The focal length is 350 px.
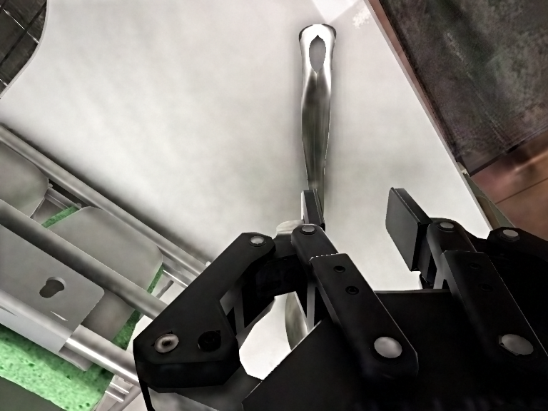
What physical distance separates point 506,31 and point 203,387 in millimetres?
1241

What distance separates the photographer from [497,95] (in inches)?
42.28

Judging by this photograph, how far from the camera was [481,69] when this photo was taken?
1035mm

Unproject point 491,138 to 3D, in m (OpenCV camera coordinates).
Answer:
(0.720, -0.220, 1.150)

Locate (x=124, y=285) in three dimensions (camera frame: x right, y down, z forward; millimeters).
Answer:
(-73, 39, 169)

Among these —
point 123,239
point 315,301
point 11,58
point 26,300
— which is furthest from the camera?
point 11,58

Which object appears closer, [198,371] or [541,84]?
[198,371]

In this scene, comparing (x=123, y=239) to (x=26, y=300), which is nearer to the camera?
(x=26, y=300)

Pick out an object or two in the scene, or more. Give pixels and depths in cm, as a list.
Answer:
- sink bottom grid (30, 23): 36.9 cm
- metal utensil (317, 111): 19.1 cm

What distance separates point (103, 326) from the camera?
149 mm

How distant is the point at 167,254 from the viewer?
0.751 ft

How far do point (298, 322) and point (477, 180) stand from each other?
1.216 metres

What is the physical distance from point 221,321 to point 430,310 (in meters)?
0.053

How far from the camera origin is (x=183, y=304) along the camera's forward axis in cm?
9.0

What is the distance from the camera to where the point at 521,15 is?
956mm

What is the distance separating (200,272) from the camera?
0.770ft

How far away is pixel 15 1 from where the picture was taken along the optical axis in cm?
38.5
